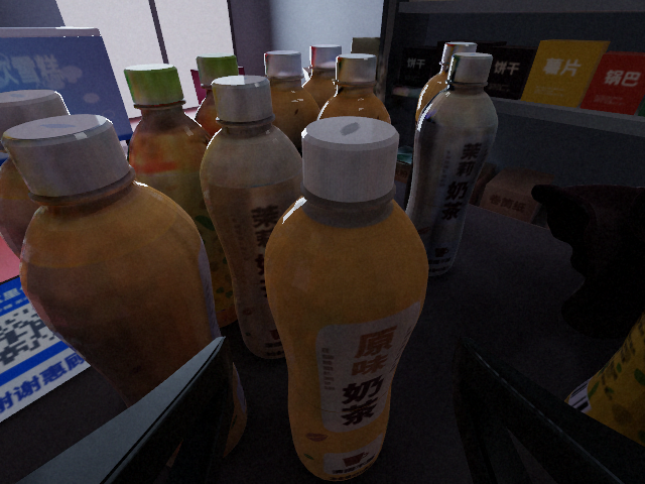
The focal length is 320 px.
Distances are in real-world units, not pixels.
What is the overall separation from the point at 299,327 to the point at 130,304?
0.202ft

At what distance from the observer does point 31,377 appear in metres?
0.26

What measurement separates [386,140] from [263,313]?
0.18 meters

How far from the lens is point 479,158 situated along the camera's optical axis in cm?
27.1

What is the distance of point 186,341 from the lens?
0.464 ft

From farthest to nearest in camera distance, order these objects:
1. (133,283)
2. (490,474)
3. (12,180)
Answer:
(12,180)
(133,283)
(490,474)

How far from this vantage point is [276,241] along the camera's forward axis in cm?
11.6

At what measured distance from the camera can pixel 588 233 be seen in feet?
0.69

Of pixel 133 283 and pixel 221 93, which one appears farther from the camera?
pixel 221 93

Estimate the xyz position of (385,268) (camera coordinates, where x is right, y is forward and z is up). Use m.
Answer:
(0.020, 0.102, -0.009)

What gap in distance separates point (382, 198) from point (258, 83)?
10.3 centimetres

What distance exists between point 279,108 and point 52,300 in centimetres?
23.4

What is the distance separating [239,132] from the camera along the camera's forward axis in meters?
0.17

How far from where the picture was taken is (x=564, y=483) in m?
0.05

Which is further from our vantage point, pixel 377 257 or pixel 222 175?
pixel 222 175

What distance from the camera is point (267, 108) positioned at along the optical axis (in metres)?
0.17

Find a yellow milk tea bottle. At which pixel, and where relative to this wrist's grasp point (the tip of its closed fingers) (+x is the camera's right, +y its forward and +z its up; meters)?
(367, 250), offset (0.009, 0.002, 0.033)

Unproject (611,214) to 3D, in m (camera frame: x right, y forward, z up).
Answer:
(0.254, 0.279, 0.024)

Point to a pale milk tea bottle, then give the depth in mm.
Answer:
(454, 143), 260 mm
